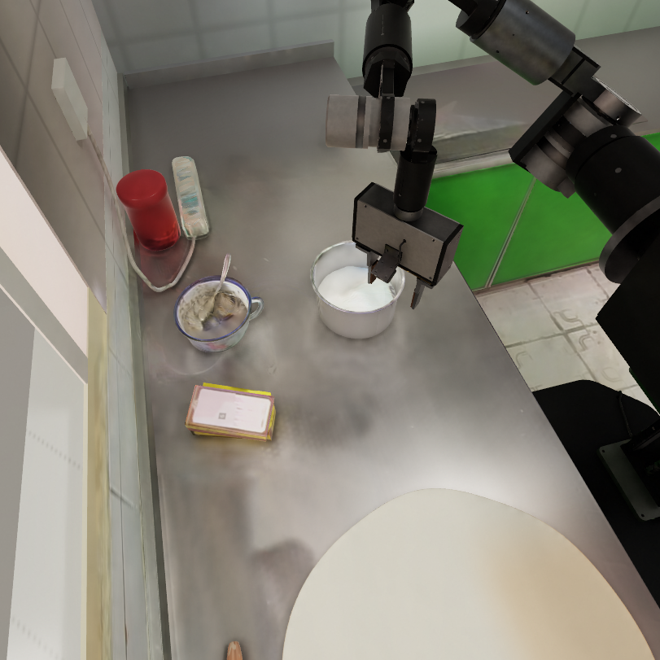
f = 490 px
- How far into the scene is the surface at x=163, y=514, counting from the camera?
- 699 mm
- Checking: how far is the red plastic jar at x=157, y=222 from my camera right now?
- 905 mm
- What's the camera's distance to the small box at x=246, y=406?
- 710 mm
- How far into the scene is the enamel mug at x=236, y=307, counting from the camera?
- 859 mm
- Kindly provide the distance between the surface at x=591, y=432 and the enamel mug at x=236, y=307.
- 944 mm
